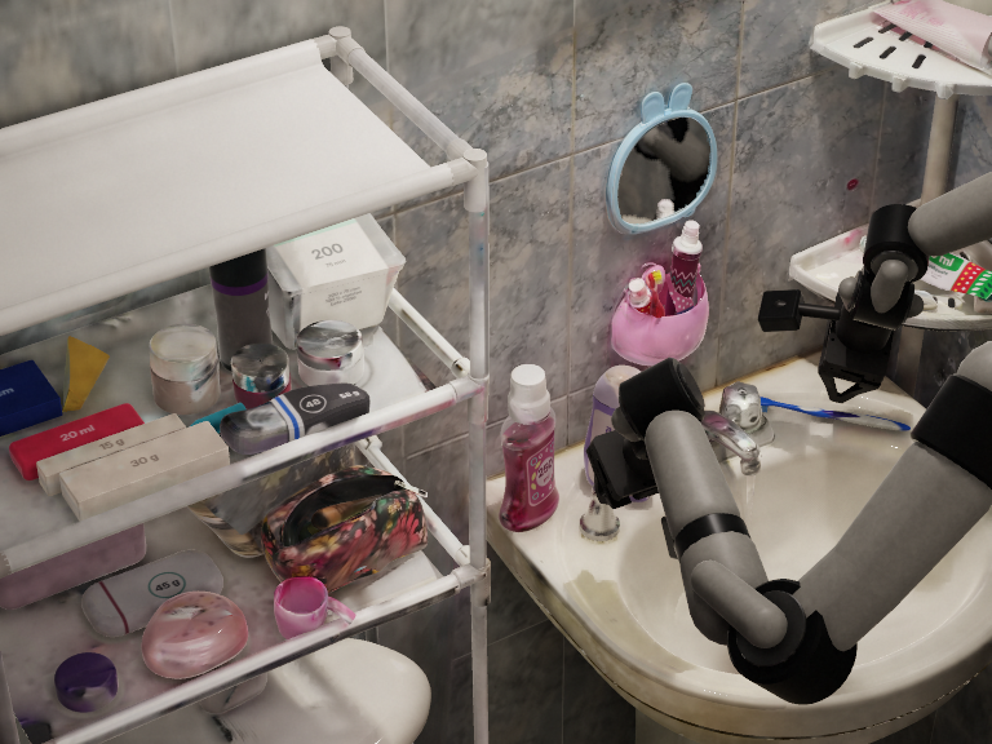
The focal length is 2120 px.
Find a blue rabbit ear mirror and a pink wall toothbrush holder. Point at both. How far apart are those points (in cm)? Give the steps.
Blue rabbit ear mirror: at (658, 175), depth ~ 215.7 cm
Pink wall toothbrush holder: at (650, 344), depth ~ 223.8 cm
Difference in the image plane ~ 17.1 cm
Depth difference = 223.8 - 215.7 = 8.1 cm
Straight-line distance = sqrt(difference in the image plane**2 + depth difference**2) = sqrt(17.1**2 + 8.1**2) = 18.9 cm
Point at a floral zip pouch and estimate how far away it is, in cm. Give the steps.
Position in the image: (317, 554)
Edge pixels: (325, 475), (367, 576)
Apparent span = sqrt((367 - 325)**2 + (576 - 475)**2) = 109 px
Actual span ~ 10.1 cm
Depth = focal length * actual span / apparent span = 2120 * 10.1 / 109 = 196.4 cm
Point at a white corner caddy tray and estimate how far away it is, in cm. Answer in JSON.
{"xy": [847, 25], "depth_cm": 217.4}
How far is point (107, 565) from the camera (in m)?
1.953
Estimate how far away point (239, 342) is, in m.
1.829
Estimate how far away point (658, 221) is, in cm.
219.1
